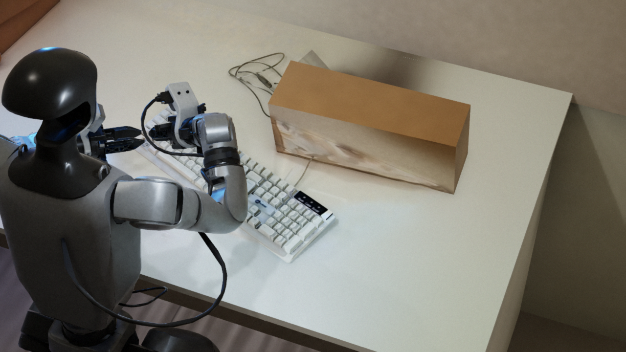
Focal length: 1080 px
**Question:** The brown box at (323,105) or the spot at (49,261): which one is farther away from the camera?
**Answer:** My answer is the brown box at (323,105).

**Question:** how far is it the spot at (330,135) to the spot at (244,174)
**Answer:** 0.23 m or so.

**Question:** Is the spot at (330,135) in front of the spot at (607,343), as seen from the camera? (yes/no)
**Answer:** Yes

**Question:** I'd like the distance from the camera to the spot at (62,282).
**Answer:** The depth is 1.72 m.

**Question:** So how far away from us is the spot at (327,219) in this picture?
**Answer:** Roughly 1.96 m.

**Question:** Distance, the spot at (327,219) to the spot at (21,251)?
**Answer:** ~0.55 m

